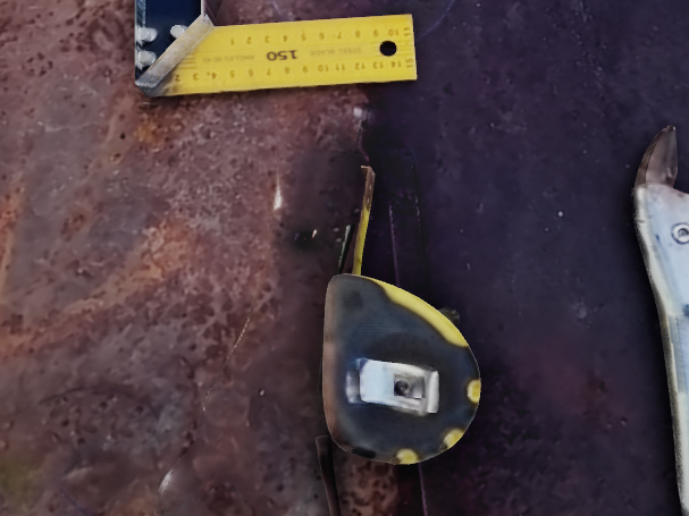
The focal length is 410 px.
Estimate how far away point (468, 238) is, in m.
0.214
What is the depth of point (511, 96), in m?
0.225
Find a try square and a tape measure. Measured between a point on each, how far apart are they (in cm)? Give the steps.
Try square: at (162, 7), depth ≈ 22.4 cm
Tape measure: at (405, 407), depth ≈ 16.6 cm
Difference across the image ≈ 24.1 cm
Depth difference = 22.4 - 16.6 = 5.8 cm
Straight-line distance = √(difference across the image² + depth difference²) = √(24.1² + 5.8²) = 24.8 cm
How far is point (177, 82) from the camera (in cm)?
22.3
